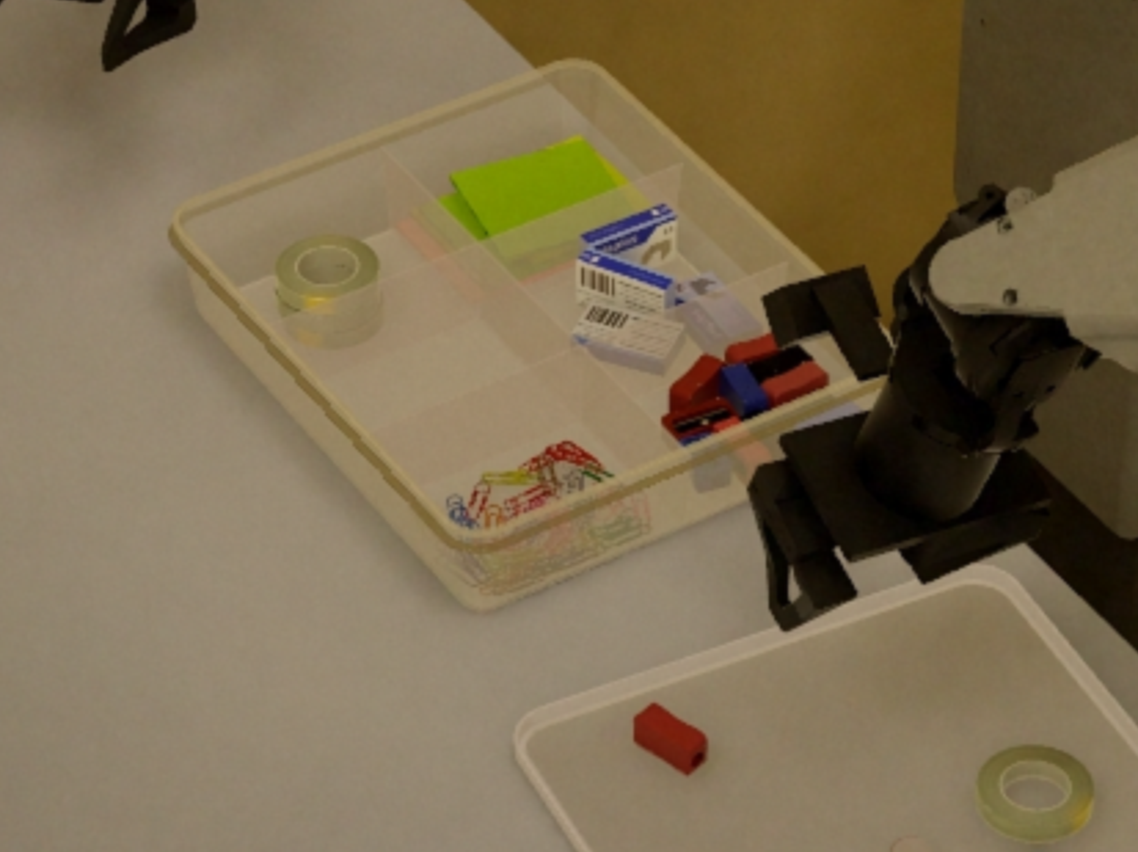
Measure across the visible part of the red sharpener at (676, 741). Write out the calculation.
Actual span: about 3.6 cm
Edge pixels: (636, 716), (706, 760)
Apparent span = sqrt((706 - 636)^2 + (760 - 716)^2) = 83 px
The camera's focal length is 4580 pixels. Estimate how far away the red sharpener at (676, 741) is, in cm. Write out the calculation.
Distance from the camera = focal length * actual span / apparent span = 4580 * 3.6 / 83 = 198.7 cm
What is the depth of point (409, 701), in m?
2.08
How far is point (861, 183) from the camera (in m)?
3.18
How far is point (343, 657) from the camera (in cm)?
210.0
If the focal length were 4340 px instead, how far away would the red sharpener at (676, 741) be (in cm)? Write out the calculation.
Distance from the camera = focal length * actual span / apparent span = 4340 * 3.6 / 83 = 188.2 cm
